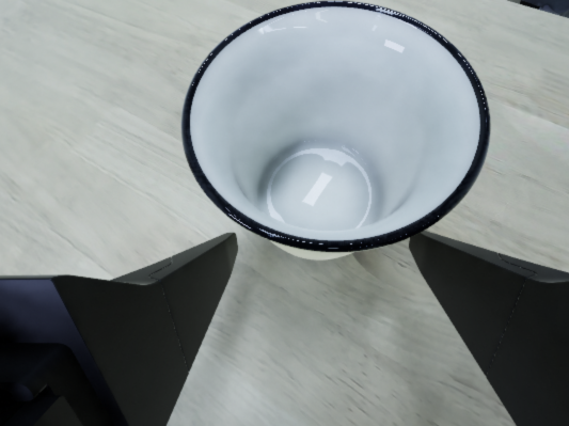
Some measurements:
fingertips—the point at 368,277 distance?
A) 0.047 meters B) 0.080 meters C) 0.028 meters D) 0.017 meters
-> A
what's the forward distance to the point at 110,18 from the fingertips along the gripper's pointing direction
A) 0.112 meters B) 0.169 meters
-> B
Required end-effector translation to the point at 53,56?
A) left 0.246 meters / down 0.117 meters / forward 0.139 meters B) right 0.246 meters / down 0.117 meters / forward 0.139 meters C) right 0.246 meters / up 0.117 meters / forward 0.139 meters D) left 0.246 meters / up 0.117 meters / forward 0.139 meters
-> D
